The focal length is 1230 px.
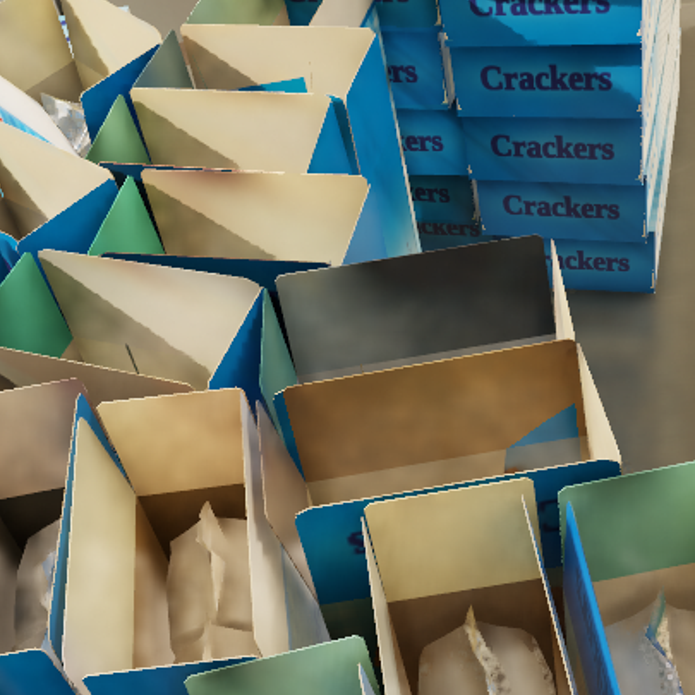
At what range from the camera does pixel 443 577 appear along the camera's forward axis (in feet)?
1.390

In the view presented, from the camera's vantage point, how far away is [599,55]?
69.4 centimetres

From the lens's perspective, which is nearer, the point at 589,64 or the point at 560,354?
the point at 560,354

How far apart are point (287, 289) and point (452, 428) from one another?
8.5cm

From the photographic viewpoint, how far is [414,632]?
446 millimetres

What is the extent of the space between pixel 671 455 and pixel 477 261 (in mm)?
334

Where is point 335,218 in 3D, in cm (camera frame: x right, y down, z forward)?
(-0.5, -5.6, 53.4)

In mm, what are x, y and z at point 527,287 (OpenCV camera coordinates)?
(71, -24, 487)

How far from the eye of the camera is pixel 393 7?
71.0 centimetres

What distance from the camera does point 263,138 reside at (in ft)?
1.932

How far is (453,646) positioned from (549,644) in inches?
1.85

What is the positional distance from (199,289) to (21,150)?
154 mm

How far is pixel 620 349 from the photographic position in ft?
2.710

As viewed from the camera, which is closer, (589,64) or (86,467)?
(86,467)

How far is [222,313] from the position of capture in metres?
0.502

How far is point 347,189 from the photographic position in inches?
20.46
